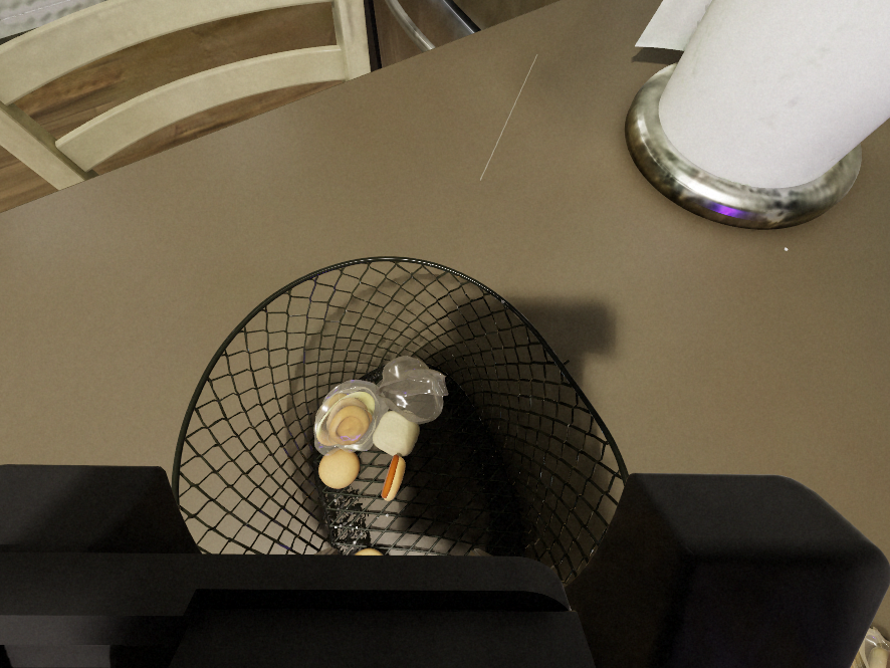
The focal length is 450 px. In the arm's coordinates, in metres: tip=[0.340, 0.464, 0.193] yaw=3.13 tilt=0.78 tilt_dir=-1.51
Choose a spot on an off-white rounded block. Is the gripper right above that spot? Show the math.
Off-white rounded block: at (400, 441)
Where the gripper would land: (421, 536)
Offset right in the picture ≈ -0.014 m
Offset up in the picture ≈ 0.051 m
Picture right, in the arm's axes = (cos(yaw), sin(yaw)) = (cos(3.13), sin(3.13)) = (-1.000, 0.012)
Picture up, in the arm's axes = (-sin(yaw), cos(yaw)) = (-0.012, -1.000)
Move = offset right × picture right + offset up × picture up = -0.014 × (-1.000, 0.012) + 0.051 × (-0.012, -1.000) = (0.013, -0.051) m
Target = tip + move = (0.340, 0.464) + (0.013, -0.051) = (0.353, 0.413) m
Distance to move = √(0.013² + (-0.051)²) = 0.053 m
Lined up (within 0.02 m)? 0.053 ≥ 0.02, so no
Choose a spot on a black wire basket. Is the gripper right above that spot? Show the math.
Black wire basket: at (498, 487)
Where the gripper would land: (421, 536)
Offset right in the picture ≈ 0.047 m
Offset up in the picture ≈ 0.026 m
Picture right, in the arm's axes = (cos(yaw), sin(yaw)) = (cos(3.13), sin(3.13)) = (-1.000, 0.012)
Picture up, in the arm's axes = (-sin(yaw), cos(yaw)) = (-0.012, -1.000)
Move = offset right × picture right + offset up × picture up = 0.047 × (-1.000, 0.012) + 0.026 × (-0.012, -1.000) = (-0.047, -0.025) m
Target = tip + move = (0.340, 0.464) + (-0.047, -0.025) = (0.293, 0.439) m
Distance to move = √((-0.047)² + (-0.025)²) = 0.053 m
Lined up (within 0.02 m)? 0.053 ≥ 0.02, so no
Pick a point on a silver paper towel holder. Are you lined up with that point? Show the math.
Silver paper towel holder: at (652, 154)
Where the gripper would land: (421, 536)
Offset right in the picture ≈ 0.182 m
Offset up in the picture ≈ 0.272 m
Picture right, in the arm's axes = (cos(yaw), sin(yaw)) = (cos(3.13), sin(3.13)) = (-1.000, 0.012)
Picture up, in the arm's axes = (-sin(yaw), cos(yaw)) = (-0.012, -1.000)
Move = offset right × picture right + offset up × picture up = 0.182 × (-1.000, 0.012) + 0.272 × (-0.012, -1.000) = (-0.185, -0.270) m
Target = tip + move = (0.340, 0.464) + (-0.185, -0.270) = (0.155, 0.194) m
Distance to move = √((-0.185)² + (-0.270)²) = 0.327 m
Lined up (within 0.02 m)? 0.327 ≥ 0.02, so no
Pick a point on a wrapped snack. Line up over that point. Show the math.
Wrapped snack: at (346, 432)
Where the gripper would land: (421, 536)
Offset right in the picture ≈ -0.045 m
Offset up in the picture ≈ 0.053 m
Picture right, in the arm's axes = (cos(yaw), sin(yaw)) = (cos(3.13), sin(3.13)) = (-1.000, 0.012)
Picture up, in the arm's axes = (-sin(yaw), cos(yaw)) = (-0.012, -1.000)
Move = offset right × picture right + offset up × picture up = -0.045 × (-1.000, 0.012) + 0.053 × (-0.012, -1.000) = (0.044, -0.054) m
Target = tip + move = (0.340, 0.464) + (0.044, -0.054) = (0.384, 0.410) m
Distance to move = √(0.044² + (-0.054)²) = 0.070 m
Already lined up (within 0.02 m)? 0.070 ≥ 0.02, so no
